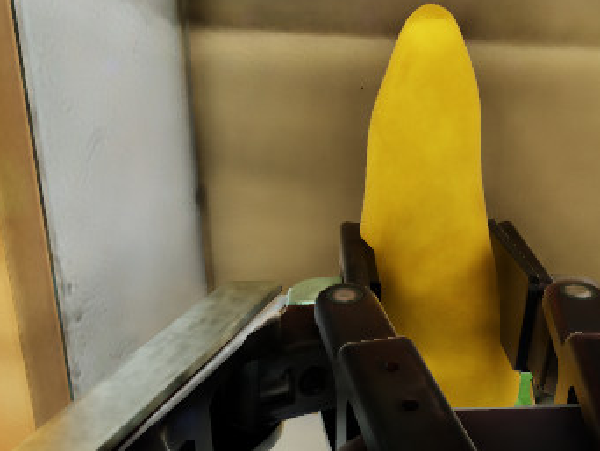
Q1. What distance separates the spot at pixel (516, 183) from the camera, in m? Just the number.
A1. 0.176

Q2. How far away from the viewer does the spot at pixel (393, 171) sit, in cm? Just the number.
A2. 14.3

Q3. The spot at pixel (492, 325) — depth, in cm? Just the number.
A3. 14.9

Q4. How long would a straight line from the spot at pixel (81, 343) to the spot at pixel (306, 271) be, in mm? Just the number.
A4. 80

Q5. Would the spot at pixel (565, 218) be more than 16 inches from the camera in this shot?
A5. nope

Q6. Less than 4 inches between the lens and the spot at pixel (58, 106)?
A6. nope

